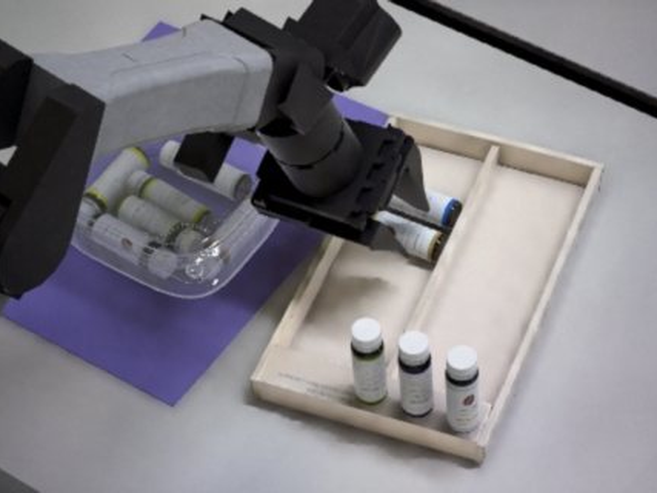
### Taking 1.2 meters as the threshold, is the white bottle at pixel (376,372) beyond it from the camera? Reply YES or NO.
YES

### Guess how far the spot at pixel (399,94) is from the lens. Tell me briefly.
About 1.86 meters from the camera.

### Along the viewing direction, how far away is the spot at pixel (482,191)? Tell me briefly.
The spot at pixel (482,191) sits about 1.77 meters away.

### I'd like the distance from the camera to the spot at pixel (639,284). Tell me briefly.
I'd estimate 1.72 meters.

